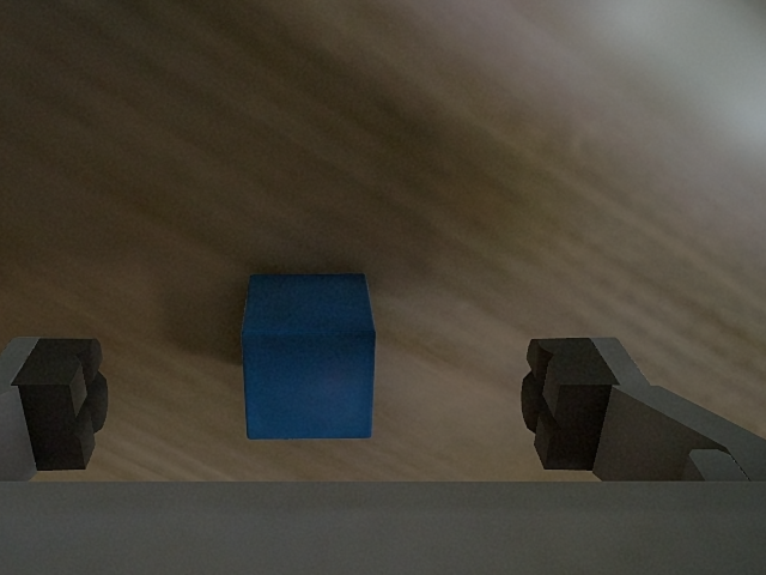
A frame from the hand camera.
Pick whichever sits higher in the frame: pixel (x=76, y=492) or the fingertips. the fingertips
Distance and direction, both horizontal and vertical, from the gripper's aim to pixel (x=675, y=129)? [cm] right 7.3 cm, then up 3.6 cm
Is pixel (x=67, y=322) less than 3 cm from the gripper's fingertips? no
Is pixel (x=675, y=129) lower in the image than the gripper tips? no
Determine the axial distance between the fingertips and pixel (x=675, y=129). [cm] 3.1 cm
